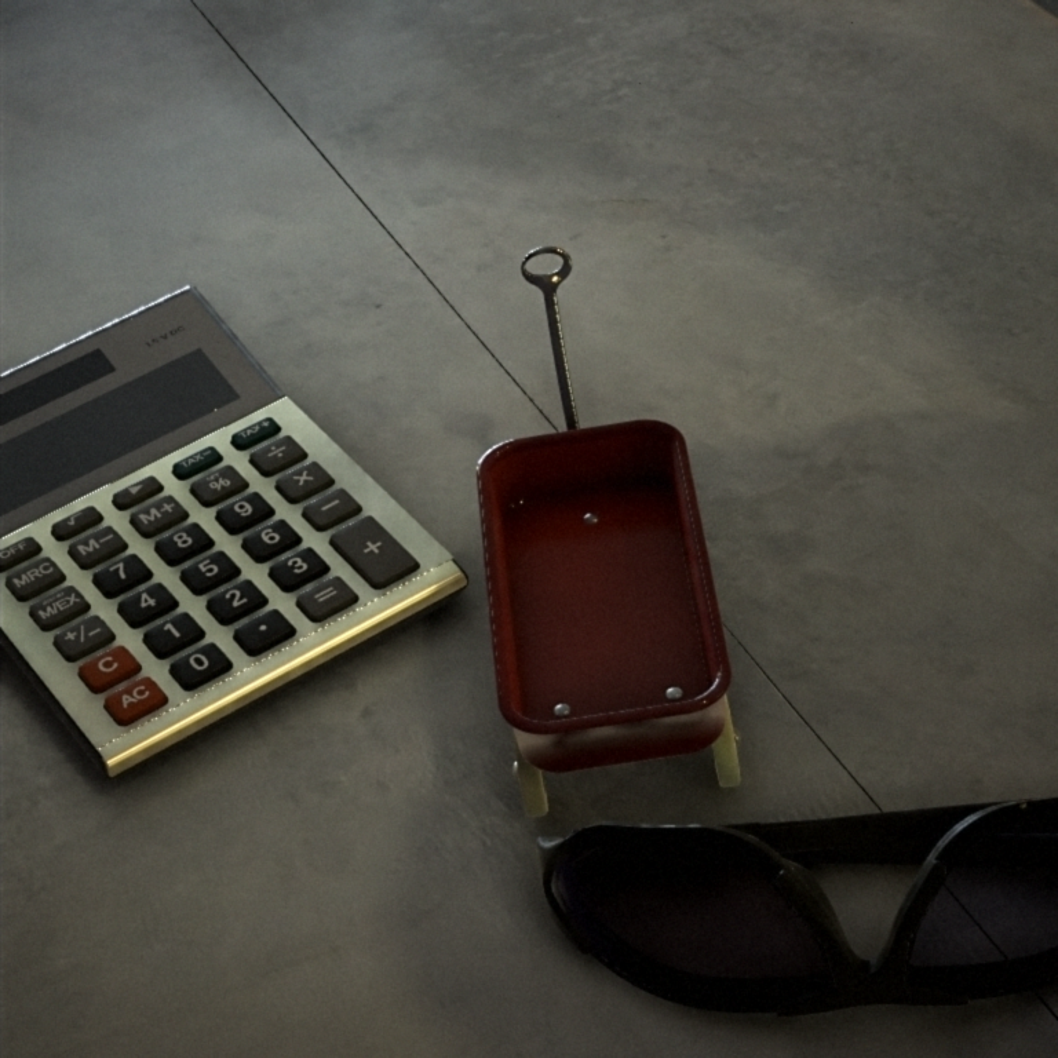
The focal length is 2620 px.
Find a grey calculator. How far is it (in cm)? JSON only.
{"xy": [185, 463], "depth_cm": 67.9}
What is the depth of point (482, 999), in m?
0.549
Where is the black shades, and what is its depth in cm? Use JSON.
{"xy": [606, 889], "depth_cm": 53.8}
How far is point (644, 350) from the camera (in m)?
0.716
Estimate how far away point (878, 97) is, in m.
0.798
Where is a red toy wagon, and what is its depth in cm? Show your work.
Location: (576, 674)
Edge pixels: (482, 540), (698, 507)
Apparent span = √((698 − 482)² + (540 − 507)²) = 219 px
Actual span ≈ 5.0 cm
Depth = focal length × actual span / apparent span = 2620 × 5.0 / 219 = 59.8 cm
